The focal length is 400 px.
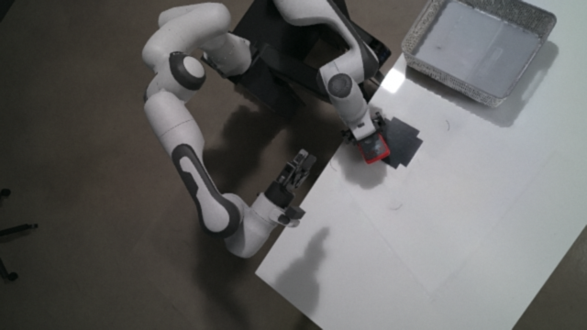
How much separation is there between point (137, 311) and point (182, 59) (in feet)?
6.279

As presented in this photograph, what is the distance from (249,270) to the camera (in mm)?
2256

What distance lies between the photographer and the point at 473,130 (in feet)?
4.293

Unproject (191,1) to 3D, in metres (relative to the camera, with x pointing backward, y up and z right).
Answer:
(-2.614, 1.075, -0.672)

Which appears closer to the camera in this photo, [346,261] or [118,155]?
[346,261]

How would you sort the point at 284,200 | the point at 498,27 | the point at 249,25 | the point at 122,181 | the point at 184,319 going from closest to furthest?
the point at 284,200, the point at 498,27, the point at 249,25, the point at 184,319, the point at 122,181

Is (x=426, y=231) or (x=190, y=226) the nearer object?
(x=426, y=231)

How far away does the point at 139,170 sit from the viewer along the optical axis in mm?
2555

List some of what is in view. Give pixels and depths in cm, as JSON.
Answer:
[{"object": "gray container", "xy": [463, 50], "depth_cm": 134.7}]

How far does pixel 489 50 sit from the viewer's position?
1323mm

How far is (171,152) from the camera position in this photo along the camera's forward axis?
39.67 inches

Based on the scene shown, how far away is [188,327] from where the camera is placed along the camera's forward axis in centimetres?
231.7

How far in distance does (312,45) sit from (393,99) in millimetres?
629

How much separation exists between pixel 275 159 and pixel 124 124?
3.604 feet

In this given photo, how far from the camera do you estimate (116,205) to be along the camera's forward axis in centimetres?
257.1

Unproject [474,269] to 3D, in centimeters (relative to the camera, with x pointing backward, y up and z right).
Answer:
(-125.4, -33.1, 57.1)

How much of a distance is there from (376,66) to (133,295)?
82.47 inches

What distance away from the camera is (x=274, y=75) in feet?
6.095
